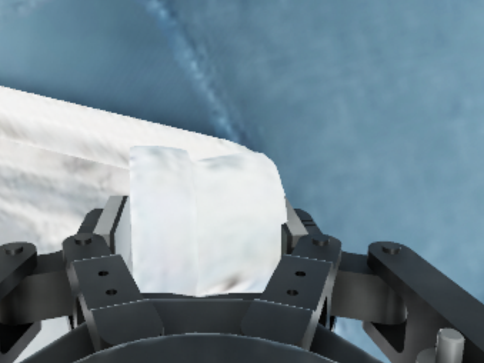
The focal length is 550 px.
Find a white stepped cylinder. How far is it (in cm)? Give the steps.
Pixel: (236, 265)
Opposite edges: (197, 225), (286, 221)
Apparent size = √((286 − 197)² + (225 − 221)²) = 89 px
Actual size ≈ 2.8 cm
Distance from the camera = focal length × actual size / apparent size = 550 × 2.8 / 89 = 17.3 cm
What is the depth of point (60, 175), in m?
0.274
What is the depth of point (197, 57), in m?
0.274
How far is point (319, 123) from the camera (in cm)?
27.3
